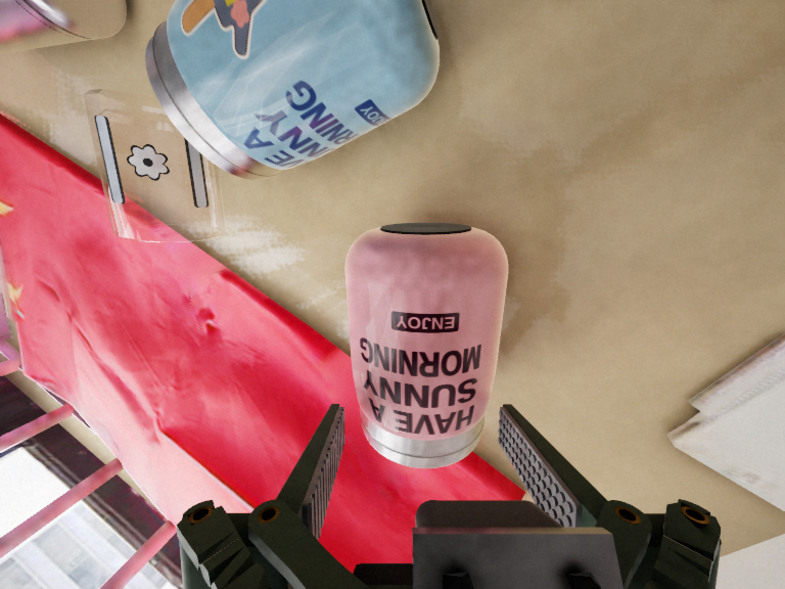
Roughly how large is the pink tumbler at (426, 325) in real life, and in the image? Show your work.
True span ≈ 12.4 cm
Edge pixels: (426, 222), (426, 468)
Span in pixels = 468 - 222 = 246 px
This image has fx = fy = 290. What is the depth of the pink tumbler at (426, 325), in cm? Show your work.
Depth = focal length × true span / span in pixels = 290 × 12.4 / 246 = 14.6 cm
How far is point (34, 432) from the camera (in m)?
0.435
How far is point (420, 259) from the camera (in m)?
0.114
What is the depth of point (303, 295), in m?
0.242
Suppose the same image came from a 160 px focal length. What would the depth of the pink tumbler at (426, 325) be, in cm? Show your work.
Depth = focal length × true span / span in pixels = 160 × 12.4 / 246 = 8.1 cm
